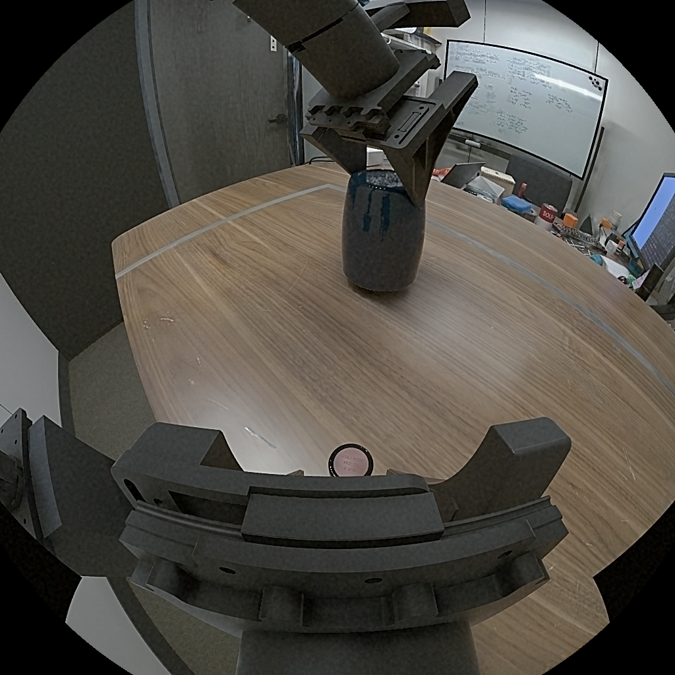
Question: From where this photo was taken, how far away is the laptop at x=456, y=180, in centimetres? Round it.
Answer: 76 cm

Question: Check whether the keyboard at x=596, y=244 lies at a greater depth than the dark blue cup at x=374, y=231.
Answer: Yes

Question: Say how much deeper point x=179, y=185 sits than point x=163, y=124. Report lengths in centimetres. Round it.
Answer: 33 cm

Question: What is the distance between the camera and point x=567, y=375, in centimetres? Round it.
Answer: 21 cm

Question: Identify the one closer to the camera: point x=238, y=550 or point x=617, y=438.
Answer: Point x=238, y=550

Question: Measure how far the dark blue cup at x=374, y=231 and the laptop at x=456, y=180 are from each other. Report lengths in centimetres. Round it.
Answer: 79 cm

